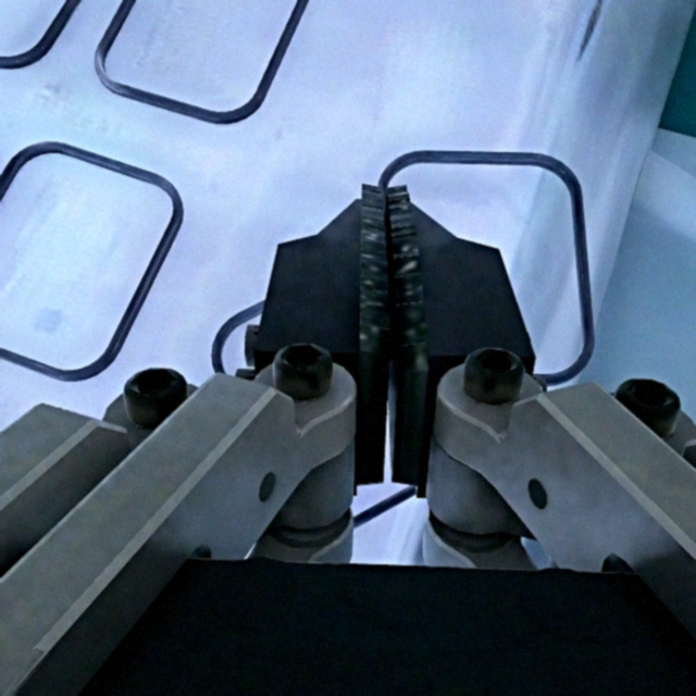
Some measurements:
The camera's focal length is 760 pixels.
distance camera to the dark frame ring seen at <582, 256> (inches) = 5.1
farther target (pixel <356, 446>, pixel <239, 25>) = pixel <239, 25>
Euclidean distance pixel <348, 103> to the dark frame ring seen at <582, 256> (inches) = 2.3
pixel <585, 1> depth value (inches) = 6.7
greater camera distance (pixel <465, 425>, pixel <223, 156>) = pixel <223, 156>
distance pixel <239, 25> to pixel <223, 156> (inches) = 1.2
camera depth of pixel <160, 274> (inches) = 5.6
